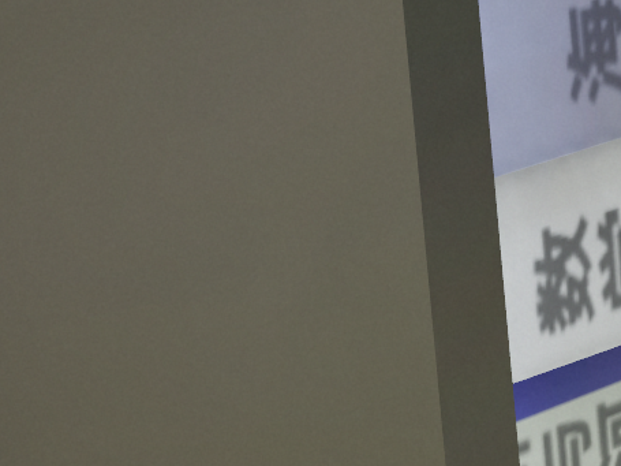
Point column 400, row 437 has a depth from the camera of 59 cm.
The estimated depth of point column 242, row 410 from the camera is 61 cm.
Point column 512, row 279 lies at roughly 70 cm from the camera.
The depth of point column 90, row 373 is 63 cm.
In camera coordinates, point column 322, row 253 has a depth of 59 cm.
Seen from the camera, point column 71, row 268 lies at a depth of 62 cm.
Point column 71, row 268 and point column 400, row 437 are 7 cm apart.
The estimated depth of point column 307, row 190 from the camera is 59 cm.
